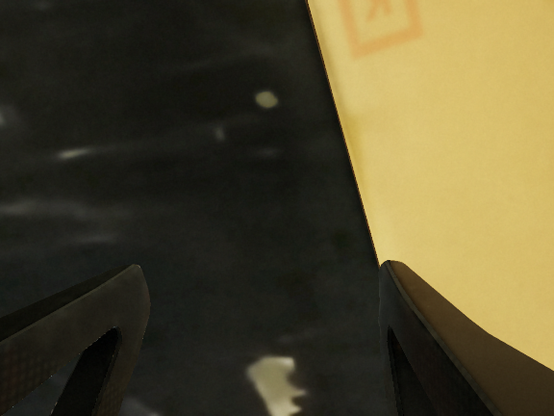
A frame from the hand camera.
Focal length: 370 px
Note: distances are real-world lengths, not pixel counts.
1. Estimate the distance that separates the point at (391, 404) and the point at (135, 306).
5.9 cm
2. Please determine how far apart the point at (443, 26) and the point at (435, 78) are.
2.0 cm
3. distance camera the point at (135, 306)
8.7 cm
